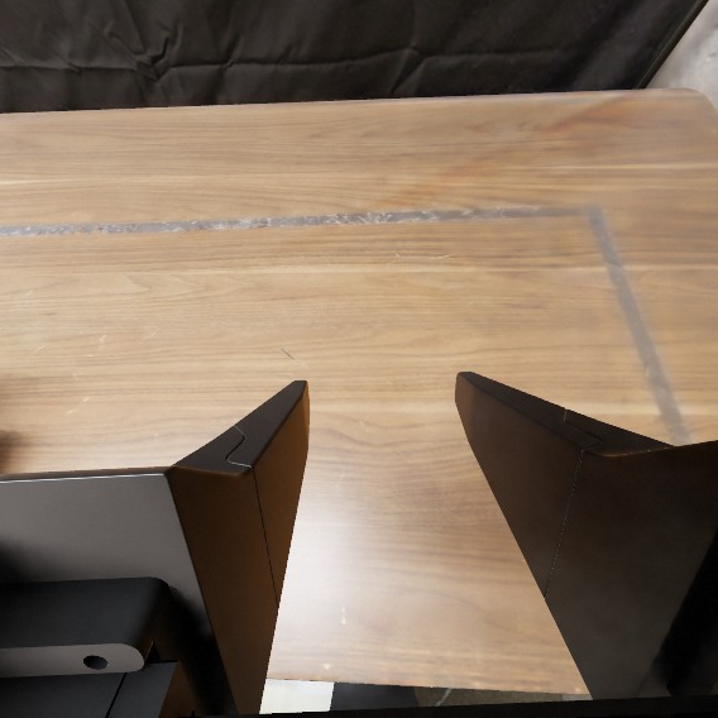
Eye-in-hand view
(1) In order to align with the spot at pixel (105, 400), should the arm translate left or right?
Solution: Left for the spot at pixel (105, 400).
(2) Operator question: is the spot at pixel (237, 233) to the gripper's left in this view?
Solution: yes
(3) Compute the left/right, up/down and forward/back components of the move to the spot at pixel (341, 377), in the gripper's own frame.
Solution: Go 0.8 centimeters left, 12.0 centimeters down and 24.9 centimeters forward.
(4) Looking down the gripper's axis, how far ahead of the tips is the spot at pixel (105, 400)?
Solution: The spot at pixel (105, 400): 24.5 centimeters.
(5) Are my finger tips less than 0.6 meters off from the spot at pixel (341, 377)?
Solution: yes
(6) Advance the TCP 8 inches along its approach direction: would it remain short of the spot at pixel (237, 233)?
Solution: yes
